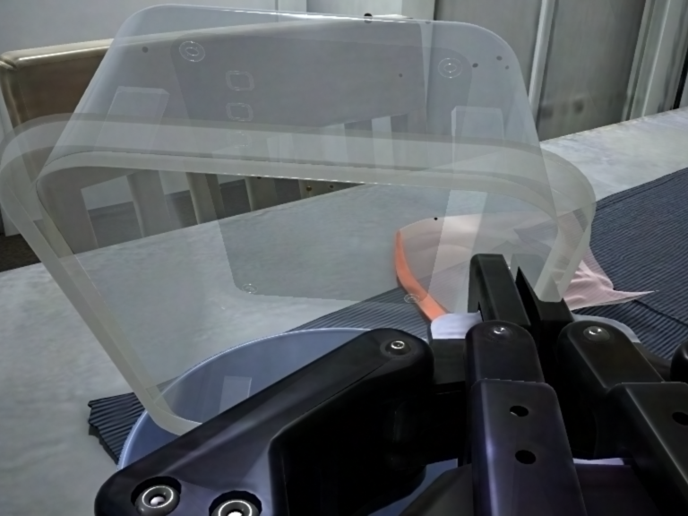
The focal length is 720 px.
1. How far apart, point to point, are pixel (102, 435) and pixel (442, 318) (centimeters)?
26.1 centimeters
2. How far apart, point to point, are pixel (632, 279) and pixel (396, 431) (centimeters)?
44.1 centimeters
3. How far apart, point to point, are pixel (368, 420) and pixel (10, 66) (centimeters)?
48.3 centimeters
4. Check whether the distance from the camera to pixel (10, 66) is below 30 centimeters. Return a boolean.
False
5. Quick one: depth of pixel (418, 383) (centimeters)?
11.6 centimeters
